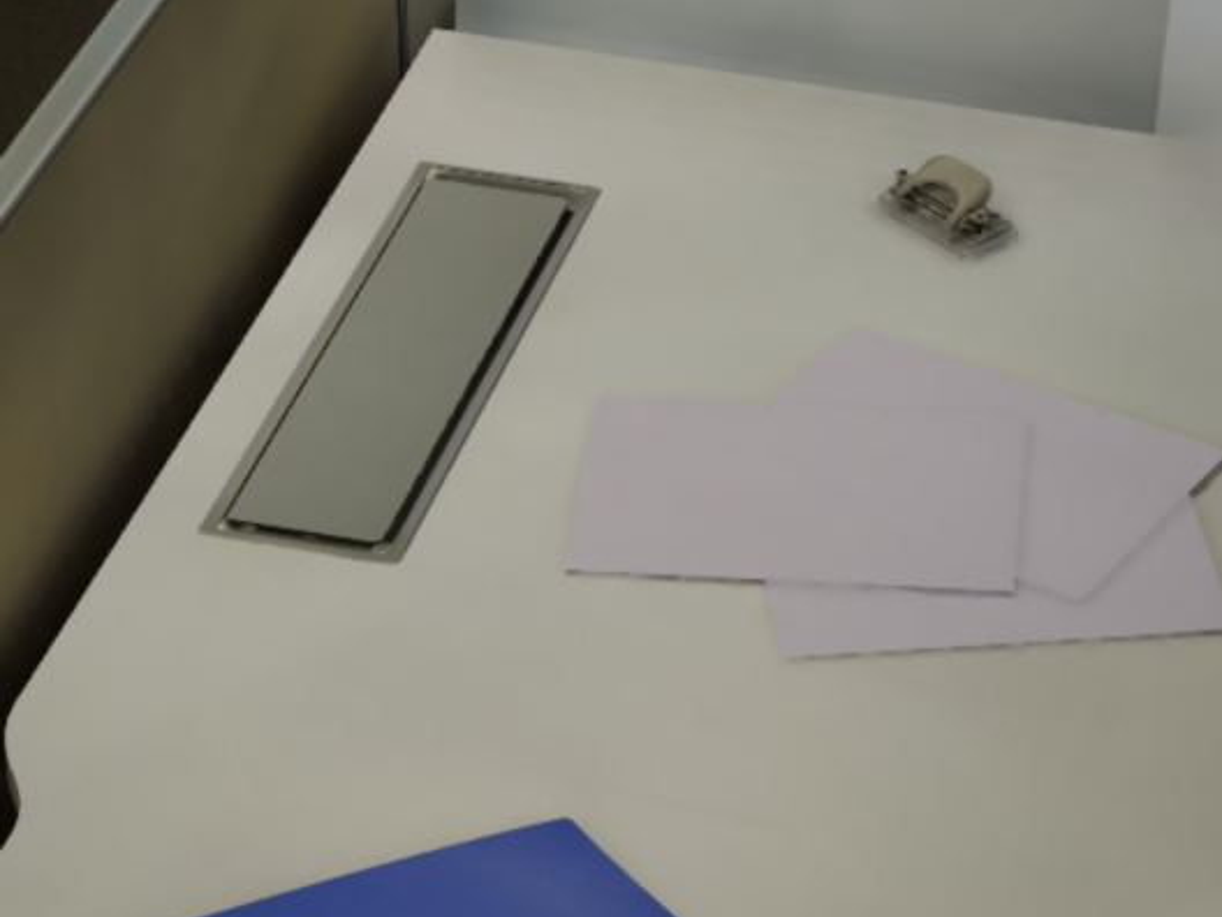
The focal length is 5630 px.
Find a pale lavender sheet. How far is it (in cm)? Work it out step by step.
Pixel: (769, 508)
Edges: (579, 482), (1020, 504)
Size in the image = √((1020 - 579)² + (504 - 482)²) = 442 px
True size ≈ 29.7 cm
Depth = focal length × true size / size in the image = 5630 × 29.7 / 442 = 378.3 cm
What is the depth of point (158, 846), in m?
3.450
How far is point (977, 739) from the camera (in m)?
3.555
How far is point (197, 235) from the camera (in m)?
3.911
